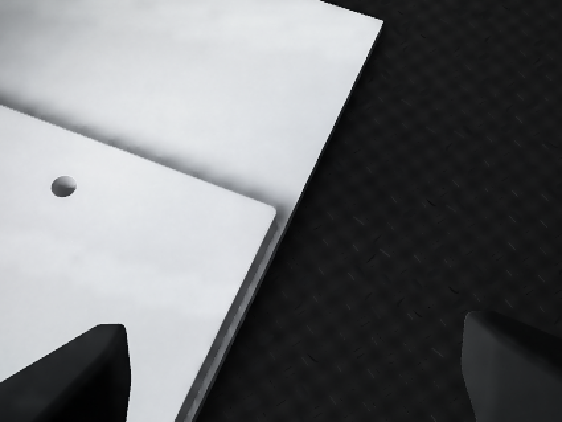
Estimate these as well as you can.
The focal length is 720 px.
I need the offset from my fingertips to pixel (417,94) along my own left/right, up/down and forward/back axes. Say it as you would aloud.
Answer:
right: sixty-six millimetres, up: six millimetres, forward: two hundred eight millimetres
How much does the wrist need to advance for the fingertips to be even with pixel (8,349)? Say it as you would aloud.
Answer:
one hundred ten millimetres
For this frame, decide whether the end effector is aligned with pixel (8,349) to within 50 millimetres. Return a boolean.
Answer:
false
